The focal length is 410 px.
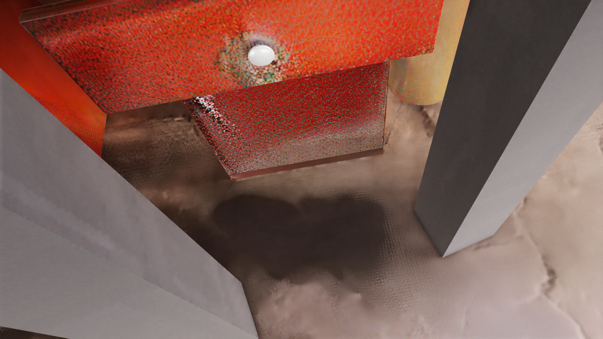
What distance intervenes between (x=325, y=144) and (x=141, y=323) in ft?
2.043

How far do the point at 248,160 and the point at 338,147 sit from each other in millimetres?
239

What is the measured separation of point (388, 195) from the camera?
1.092 m

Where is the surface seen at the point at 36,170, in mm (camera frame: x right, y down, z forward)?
(-219, 1, 336)

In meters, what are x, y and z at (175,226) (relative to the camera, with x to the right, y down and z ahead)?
(-0.204, 0.092, 0.658)

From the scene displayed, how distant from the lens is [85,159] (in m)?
0.434

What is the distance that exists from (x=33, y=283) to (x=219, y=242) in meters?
0.716

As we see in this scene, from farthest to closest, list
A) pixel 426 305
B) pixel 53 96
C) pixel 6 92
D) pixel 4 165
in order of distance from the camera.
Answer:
pixel 53 96 → pixel 426 305 → pixel 6 92 → pixel 4 165

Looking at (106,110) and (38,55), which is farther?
(38,55)

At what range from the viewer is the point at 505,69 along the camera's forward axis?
1.587 ft

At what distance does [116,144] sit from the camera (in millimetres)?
1288

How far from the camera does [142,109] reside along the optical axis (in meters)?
1.346

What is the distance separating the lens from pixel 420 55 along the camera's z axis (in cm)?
107.3

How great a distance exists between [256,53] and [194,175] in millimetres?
825

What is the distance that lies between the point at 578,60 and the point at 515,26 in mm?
72

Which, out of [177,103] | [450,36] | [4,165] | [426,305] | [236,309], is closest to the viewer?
[4,165]

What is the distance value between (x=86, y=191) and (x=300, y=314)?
685 mm

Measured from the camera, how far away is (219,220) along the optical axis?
1117 millimetres

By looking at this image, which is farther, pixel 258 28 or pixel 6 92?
pixel 258 28

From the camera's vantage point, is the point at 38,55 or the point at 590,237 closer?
the point at 590,237

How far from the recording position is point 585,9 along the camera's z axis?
35.0 centimetres

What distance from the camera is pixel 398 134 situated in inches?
46.47

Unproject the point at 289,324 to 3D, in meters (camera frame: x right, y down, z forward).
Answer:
(-0.028, 0.366, 0.964)
